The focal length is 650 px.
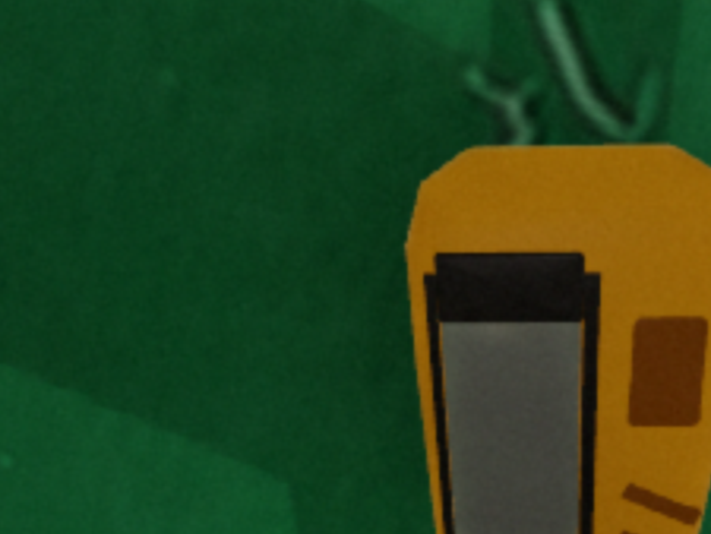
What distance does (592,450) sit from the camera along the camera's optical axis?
6.3 centimetres

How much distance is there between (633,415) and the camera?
0.061 m

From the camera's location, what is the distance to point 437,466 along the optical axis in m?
0.069

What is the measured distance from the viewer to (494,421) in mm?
65

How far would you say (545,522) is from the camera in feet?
0.216

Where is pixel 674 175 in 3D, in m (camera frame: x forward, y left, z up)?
(0.057, -0.030, 0.009)

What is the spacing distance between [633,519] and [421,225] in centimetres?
4.0

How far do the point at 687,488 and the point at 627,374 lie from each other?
16mm

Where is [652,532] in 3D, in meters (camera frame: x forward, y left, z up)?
(0.063, -0.034, -0.030)

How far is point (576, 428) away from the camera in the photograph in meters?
0.063

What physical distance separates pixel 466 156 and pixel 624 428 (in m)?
0.032

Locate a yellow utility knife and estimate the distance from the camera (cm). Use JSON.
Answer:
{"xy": [567, 434], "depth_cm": 6.3}

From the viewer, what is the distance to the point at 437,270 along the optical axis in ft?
0.209

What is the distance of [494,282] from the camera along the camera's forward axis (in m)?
0.062
